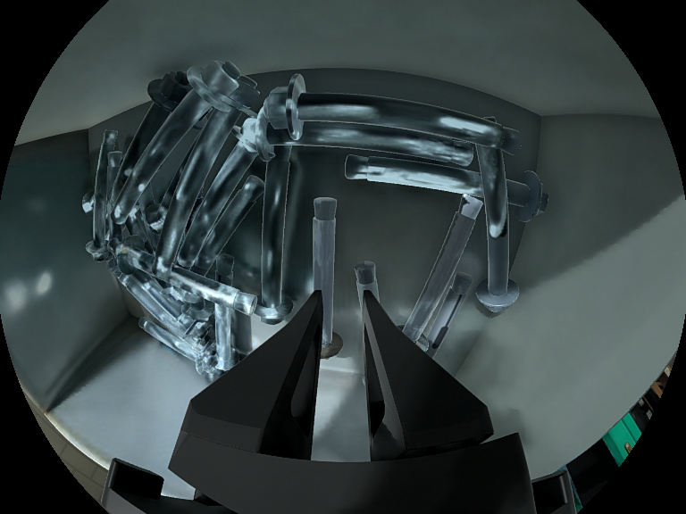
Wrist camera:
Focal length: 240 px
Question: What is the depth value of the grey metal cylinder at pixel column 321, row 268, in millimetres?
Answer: From the lens, the grey metal cylinder at pixel column 321, row 268 is about 105mm away.

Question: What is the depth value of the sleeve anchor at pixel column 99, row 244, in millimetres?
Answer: From the lens, the sleeve anchor at pixel column 99, row 244 is about 99mm away.

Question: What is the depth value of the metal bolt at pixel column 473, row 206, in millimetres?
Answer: From the lens, the metal bolt at pixel column 473, row 206 is about 86mm away.

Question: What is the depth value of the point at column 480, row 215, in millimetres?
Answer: From the lens, the point at column 480, row 215 is about 96mm away.

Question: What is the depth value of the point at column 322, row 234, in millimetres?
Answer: From the lens, the point at column 322, row 234 is about 99mm away.

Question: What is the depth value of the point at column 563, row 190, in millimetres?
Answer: From the lens, the point at column 563, row 190 is about 65mm away.

